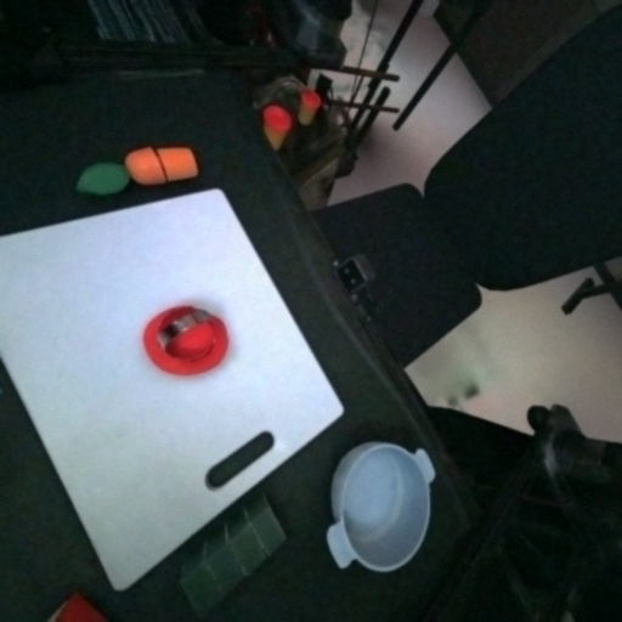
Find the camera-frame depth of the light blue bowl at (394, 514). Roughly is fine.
From the lens, the light blue bowl at (394, 514) is about 33 cm away.

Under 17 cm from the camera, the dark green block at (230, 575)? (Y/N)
N

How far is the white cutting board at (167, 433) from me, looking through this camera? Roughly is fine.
The distance between the camera and the white cutting board at (167, 433) comes out to 26 cm.

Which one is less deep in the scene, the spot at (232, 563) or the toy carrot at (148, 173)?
Of the spot at (232, 563) and the toy carrot at (148, 173), the one in front from the camera's view is the spot at (232, 563).

